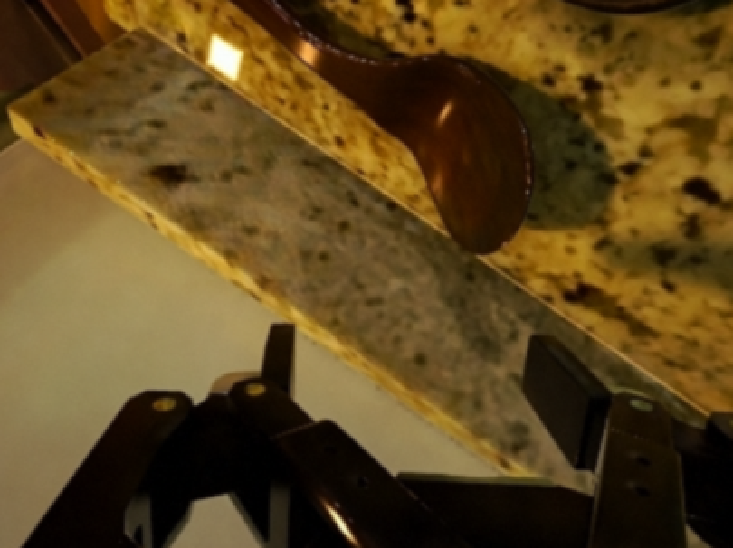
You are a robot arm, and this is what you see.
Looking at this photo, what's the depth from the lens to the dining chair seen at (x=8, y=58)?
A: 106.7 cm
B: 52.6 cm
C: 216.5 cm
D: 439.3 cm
A: 106.7 cm
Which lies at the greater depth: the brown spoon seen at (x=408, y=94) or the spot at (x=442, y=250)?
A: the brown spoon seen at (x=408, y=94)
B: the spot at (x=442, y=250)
B: the spot at (x=442, y=250)
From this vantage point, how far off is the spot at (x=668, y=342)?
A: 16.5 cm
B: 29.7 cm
B: 29.7 cm
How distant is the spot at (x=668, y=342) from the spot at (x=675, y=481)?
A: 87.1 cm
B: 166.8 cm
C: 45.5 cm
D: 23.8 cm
D: 23.8 cm
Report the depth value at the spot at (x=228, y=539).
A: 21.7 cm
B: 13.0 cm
A: 21.7 cm
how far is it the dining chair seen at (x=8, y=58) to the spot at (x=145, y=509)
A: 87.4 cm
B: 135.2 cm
B: 135.2 cm
